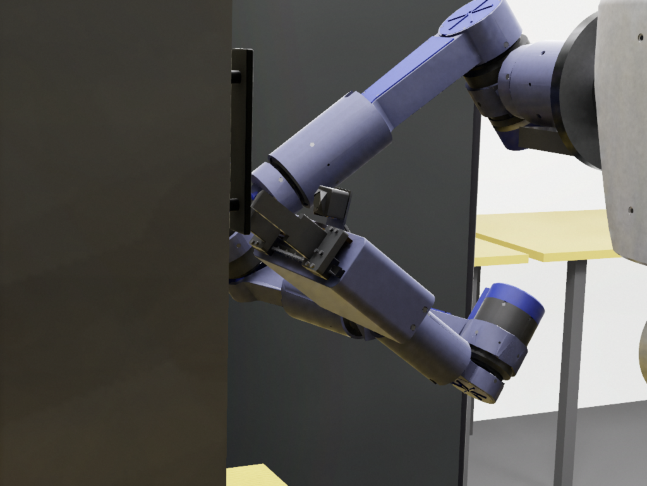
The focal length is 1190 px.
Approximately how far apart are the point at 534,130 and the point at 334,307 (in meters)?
0.39

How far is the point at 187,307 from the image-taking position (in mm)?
853

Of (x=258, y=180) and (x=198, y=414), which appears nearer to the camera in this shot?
(x=198, y=414)

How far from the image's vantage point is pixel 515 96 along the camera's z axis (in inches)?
50.34

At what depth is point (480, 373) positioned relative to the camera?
3.394 ft

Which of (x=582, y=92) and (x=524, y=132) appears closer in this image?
(x=582, y=92)

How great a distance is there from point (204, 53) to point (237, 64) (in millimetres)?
76

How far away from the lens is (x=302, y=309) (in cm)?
120.8

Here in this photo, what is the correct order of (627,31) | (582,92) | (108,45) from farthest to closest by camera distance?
(582,92)
(627,31)
(108,45)

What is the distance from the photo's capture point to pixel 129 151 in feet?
2.67

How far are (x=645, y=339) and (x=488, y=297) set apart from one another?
0.15m

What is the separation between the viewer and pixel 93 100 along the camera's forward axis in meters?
0.80

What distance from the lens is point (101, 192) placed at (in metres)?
0.81

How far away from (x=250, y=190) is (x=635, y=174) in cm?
35.4

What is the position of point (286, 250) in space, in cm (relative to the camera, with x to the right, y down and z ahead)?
(-3.0, 0.6, 96.3)

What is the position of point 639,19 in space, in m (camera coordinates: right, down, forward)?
(0.271, -0.192, 1.020)

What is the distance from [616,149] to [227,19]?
409 millimetres

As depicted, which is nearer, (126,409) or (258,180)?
(126,409)

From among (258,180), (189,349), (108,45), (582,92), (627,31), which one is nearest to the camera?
(108,45)

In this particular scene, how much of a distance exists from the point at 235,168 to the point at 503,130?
53.6 cm

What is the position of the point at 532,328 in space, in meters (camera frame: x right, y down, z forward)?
(0.186, 0.076, 1.058)

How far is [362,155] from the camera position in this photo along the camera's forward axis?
1.28 m

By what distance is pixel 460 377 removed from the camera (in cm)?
103.3
